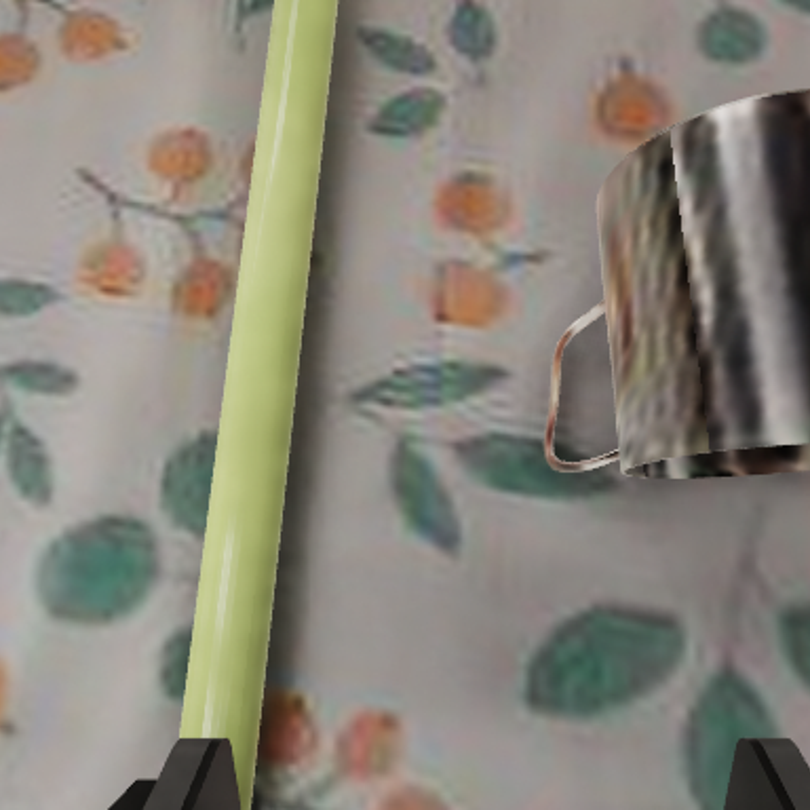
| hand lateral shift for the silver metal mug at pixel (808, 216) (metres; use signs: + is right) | 0.065 |
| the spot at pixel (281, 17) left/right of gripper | left |
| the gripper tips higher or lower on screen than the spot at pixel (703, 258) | lower |
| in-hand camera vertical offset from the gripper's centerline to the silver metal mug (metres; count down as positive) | -0.081 |
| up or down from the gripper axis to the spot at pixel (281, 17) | up |
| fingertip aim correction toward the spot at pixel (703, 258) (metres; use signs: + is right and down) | [0.047, -0.072] |
